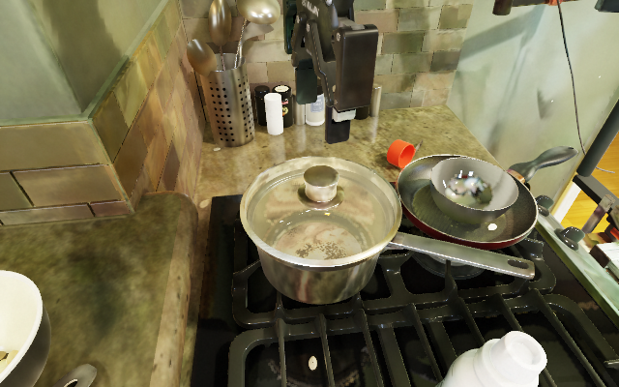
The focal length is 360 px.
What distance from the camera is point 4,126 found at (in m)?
0.329

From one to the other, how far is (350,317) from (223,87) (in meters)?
0.507

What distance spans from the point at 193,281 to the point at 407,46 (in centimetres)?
69.2

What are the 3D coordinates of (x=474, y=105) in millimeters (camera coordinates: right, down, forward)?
(453, -241, 994)

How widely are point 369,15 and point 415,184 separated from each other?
0.416 meters

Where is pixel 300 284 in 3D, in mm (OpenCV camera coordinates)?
(-11, 105, 415)

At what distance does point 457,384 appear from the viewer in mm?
261

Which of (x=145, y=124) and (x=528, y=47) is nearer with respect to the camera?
(x=145, y=124)

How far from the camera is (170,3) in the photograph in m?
0.661

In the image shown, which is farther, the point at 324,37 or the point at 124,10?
the point at 124,10

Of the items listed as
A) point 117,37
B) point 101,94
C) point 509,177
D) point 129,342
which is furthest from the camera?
point 509,177

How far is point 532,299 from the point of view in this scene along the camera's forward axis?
468 millimetres

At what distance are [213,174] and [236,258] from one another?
0.870 ft

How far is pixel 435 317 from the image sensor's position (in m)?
0.465

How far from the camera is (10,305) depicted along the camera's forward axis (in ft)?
0.930

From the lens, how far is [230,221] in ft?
2.088

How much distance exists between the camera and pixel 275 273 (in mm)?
427
